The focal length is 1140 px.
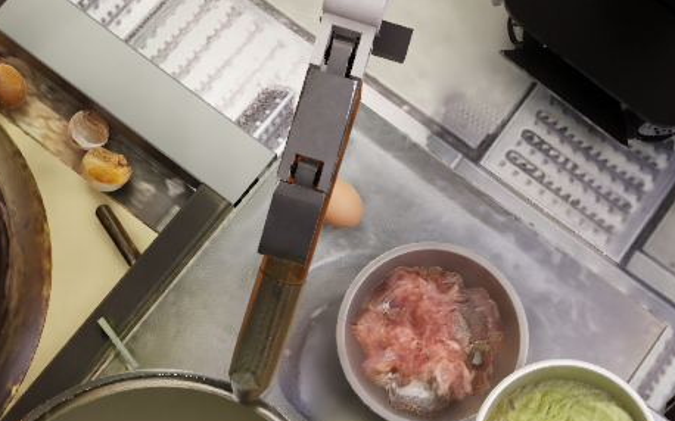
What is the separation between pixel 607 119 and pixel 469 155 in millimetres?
247

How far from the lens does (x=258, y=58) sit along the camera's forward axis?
1979 mm

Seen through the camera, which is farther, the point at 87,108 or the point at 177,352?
the point at 87,108

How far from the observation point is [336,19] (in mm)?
750

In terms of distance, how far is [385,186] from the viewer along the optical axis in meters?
1.089

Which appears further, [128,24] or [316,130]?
[128,24]

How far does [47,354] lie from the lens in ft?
3.456

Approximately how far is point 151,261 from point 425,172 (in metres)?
0.272

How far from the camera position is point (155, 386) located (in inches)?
34.21

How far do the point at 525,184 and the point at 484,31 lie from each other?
0.293m

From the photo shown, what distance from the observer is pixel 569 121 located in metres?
1.969

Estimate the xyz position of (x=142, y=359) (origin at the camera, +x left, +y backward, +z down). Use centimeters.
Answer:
(17.6, -103.1, 13.5)

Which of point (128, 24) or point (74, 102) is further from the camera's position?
point (128, 24)

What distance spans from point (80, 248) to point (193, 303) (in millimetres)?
127

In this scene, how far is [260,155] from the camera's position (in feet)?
3.561

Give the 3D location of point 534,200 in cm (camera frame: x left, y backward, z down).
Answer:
(-33.4, -192.3, -1.6)

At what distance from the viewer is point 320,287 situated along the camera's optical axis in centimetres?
105.7
